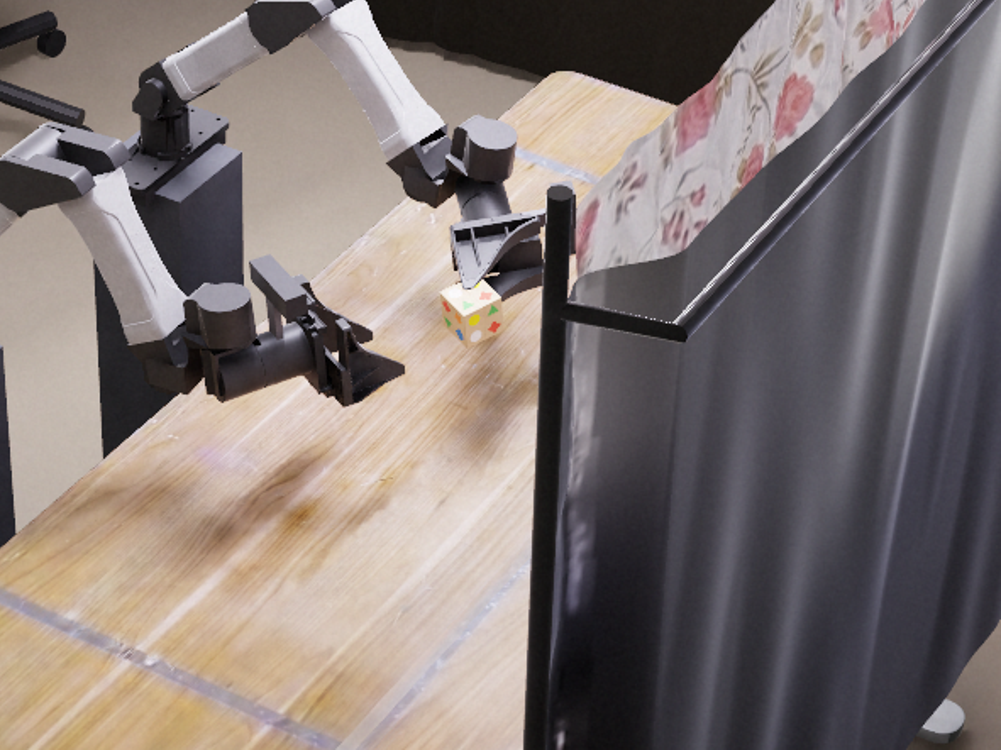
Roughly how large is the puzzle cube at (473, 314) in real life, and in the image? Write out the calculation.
True span ≈ 6.8 cm
Endpoints: (458, 283), (485, 338)
Apparent span = √((485 − 458)² + (338 − 283)²) = 61 px
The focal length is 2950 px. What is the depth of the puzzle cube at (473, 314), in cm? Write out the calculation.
Depth = focal length × true span / apparent span = 2950 × 6.8 / 61 = 328.9 cm
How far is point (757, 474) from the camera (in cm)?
252.7
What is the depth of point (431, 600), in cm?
307.5
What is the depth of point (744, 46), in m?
2.39
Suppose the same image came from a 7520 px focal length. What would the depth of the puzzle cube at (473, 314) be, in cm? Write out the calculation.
Depth = focal length × true span / apparent span = 7520 × 6.8 / 61 = 838.3 cm
